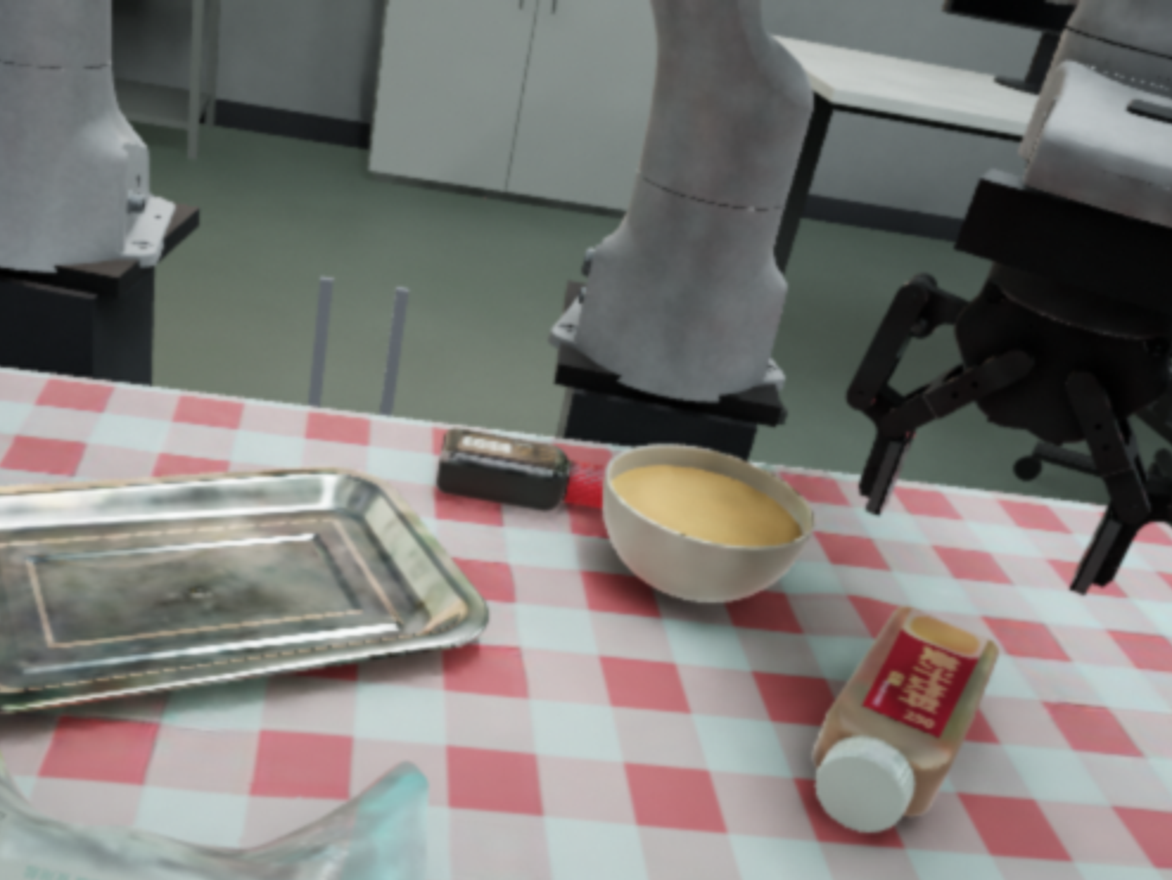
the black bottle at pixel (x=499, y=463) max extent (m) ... 0.08
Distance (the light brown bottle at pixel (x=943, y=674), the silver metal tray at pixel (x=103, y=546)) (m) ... 0.42
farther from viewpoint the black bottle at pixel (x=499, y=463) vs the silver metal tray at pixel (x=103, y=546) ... black bottle
